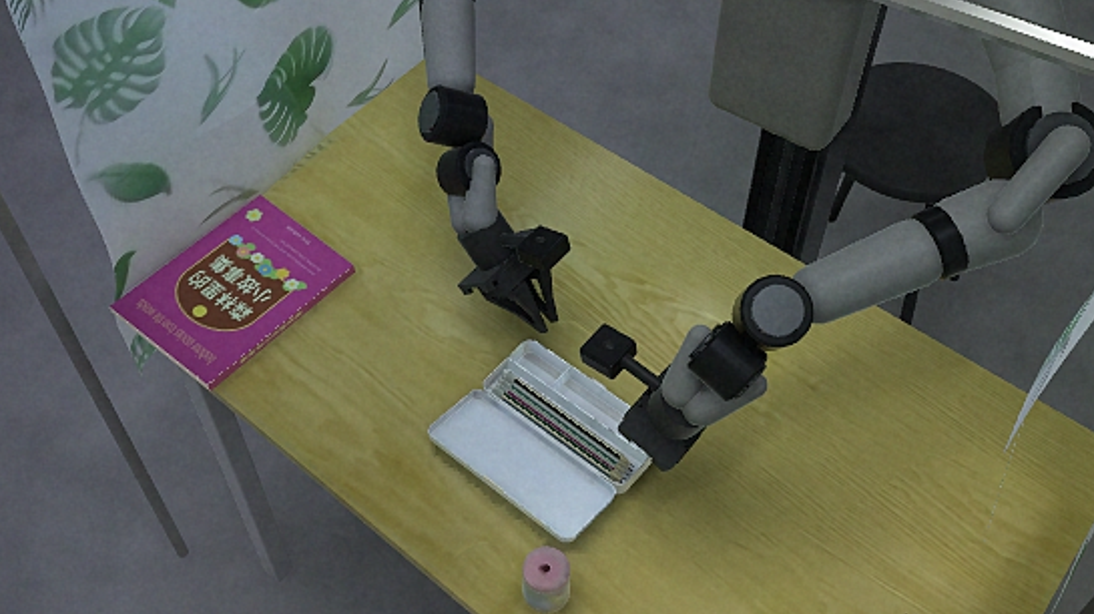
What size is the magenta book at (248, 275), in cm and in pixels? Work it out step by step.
Real span: about 23.9 cm
Endpoints: (158, 350), (305, 229)
Span in the image = sqrt((305 - 158)^2 + (350 - 229)^2) = 190 px
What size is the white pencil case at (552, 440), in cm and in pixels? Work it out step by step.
Real span: about 20.3 cm
Endpoints: (483, 387), (620, 493)
Span in the image = sqrt((620 - 483)^2 + (493 - 387)^2) = 173 px
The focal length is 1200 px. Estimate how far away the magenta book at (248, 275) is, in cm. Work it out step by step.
Depth = focal length * real span / span in the image = 1200 * 23.9 / 190 = 150.9 cm
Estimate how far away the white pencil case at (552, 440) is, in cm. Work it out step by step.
Depth = focal length * real span / span in the image = 1200 * 20.3 / 173 = 140.8 cm
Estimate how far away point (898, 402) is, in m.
1.35
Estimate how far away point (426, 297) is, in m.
1.47
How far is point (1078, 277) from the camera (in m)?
2.37
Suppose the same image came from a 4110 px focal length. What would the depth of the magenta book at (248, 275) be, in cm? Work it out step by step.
Depth = focal length * real span / span in the image = 4110 * 23.9 / 190 = 517.0 cm
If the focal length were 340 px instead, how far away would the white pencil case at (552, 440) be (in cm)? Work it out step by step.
Depth = focal length * real span / span in the image = 340 * 20.3 / 173 = 39.9 cm
